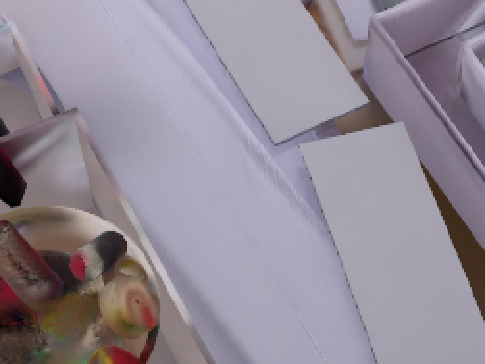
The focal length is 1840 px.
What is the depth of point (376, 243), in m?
0.831
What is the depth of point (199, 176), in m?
0.856
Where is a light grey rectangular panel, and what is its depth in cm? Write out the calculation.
Pixel: (422, 289)
Edge pixels: (344, 273), (450, 235)
Size in pixels = √((450 - 344)² + (273 - 235)²) = 113 px
Actual size ≈ 5.2 cm
Distance from the camera = focal length · actual size / size in pixels = 1840 · 5.2 / 113 = 84.7 cm
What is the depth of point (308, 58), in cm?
89.9
